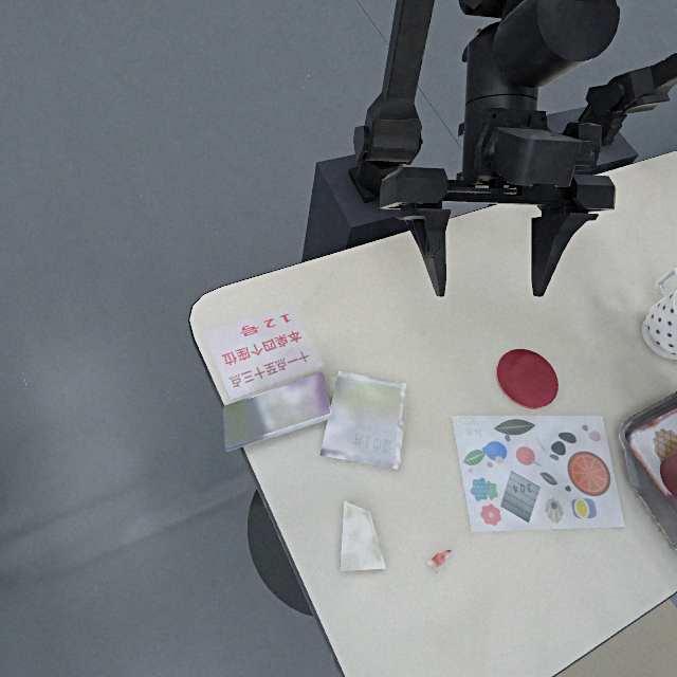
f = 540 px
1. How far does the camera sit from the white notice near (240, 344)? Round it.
71 centimeters
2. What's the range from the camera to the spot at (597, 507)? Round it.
67 centimeters
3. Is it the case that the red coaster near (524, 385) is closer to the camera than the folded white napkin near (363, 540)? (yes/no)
No
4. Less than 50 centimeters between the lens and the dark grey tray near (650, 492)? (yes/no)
No
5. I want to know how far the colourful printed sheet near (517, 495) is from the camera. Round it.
67 centimeters
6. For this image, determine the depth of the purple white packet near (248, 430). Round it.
64 centimeters
